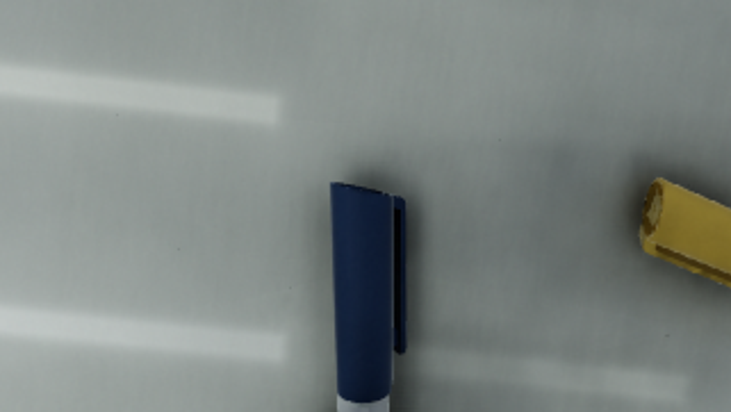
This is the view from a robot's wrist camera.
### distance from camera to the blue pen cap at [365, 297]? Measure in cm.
Approx. 11.2 centimeters.

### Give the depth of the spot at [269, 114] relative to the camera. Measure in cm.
Approx. 11.9 centimeters.

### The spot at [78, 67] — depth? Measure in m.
Approx. 0.121 meters.

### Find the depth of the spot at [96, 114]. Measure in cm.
Approx. 12.3 centimeters.

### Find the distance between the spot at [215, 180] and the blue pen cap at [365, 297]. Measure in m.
Approx. 0.039 meters.

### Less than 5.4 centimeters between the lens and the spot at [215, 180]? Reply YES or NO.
NO.

